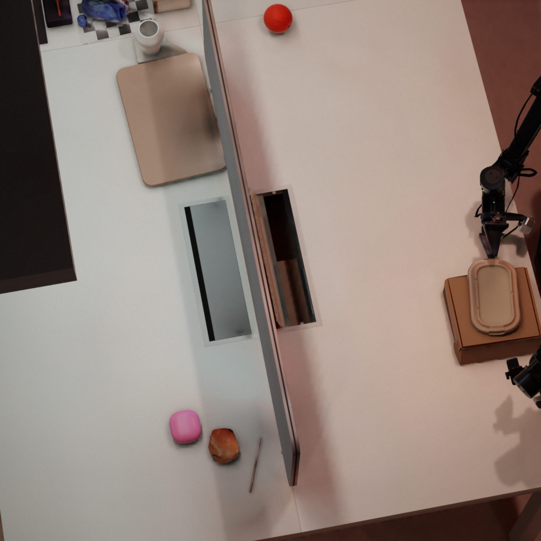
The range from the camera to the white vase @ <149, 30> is 4.51 meters.
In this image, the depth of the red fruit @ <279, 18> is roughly 4.51 meters.
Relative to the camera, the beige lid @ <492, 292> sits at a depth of 4.22 meters.
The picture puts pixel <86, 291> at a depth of 4.29 meters.
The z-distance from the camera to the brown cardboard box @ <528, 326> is 4.20 meters.
